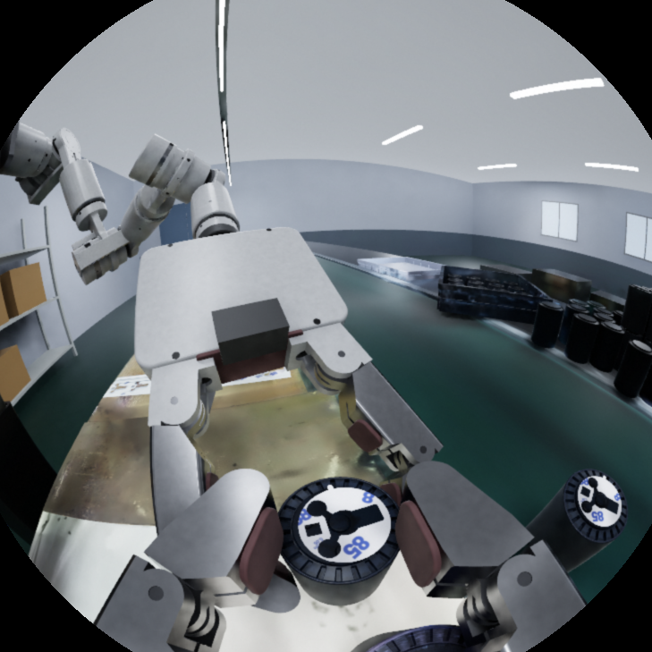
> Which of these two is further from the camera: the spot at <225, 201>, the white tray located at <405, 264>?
the white tray located at <405, 264>
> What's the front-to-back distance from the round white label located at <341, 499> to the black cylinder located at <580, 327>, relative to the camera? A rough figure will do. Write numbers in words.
twenty centimetres
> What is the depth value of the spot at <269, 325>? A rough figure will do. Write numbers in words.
fourteen centimetres
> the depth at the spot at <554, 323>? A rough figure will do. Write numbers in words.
thirty-six centimetres
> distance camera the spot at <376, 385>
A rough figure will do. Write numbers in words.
sixteen centimetres
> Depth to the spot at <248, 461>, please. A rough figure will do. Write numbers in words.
twenty-two centimetres
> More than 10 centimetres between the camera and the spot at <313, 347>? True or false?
true
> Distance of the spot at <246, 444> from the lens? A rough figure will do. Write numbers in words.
twenty-five centimetres
